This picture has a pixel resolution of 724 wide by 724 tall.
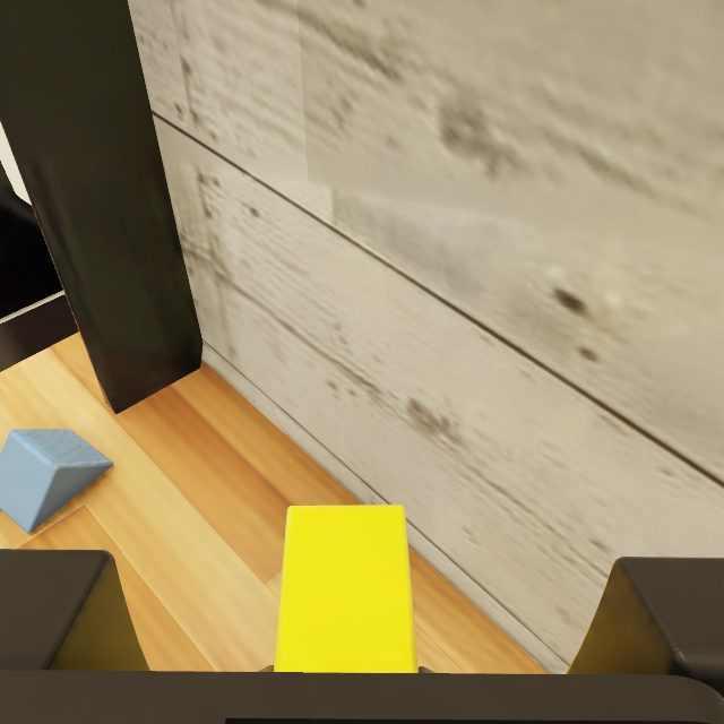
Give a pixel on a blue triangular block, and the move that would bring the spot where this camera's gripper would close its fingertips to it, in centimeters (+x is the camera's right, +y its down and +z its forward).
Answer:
[26,476], offset (-12.0, -2.6, 11.4)

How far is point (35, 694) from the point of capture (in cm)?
3.9

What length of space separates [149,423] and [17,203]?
259 mm

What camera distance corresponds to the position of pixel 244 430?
11.80 inches

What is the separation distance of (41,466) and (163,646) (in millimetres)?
80

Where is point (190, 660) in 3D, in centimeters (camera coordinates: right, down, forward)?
(-5.6, 9.7, 23.5)

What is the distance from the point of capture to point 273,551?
0.26 metres

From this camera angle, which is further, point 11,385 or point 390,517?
point 11,385

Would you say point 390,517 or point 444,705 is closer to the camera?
point 444,705

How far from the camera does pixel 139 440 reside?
29.6cm

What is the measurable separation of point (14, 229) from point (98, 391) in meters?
0.22

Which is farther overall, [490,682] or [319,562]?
[319,562]

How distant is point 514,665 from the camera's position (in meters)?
0.23

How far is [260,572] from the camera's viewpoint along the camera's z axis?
256 mm

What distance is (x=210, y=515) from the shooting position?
0.893ft

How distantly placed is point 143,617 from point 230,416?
89 mm

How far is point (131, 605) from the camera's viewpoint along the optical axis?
0.813 feet

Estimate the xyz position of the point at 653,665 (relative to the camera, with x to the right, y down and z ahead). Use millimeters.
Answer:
(19, 20, 47)
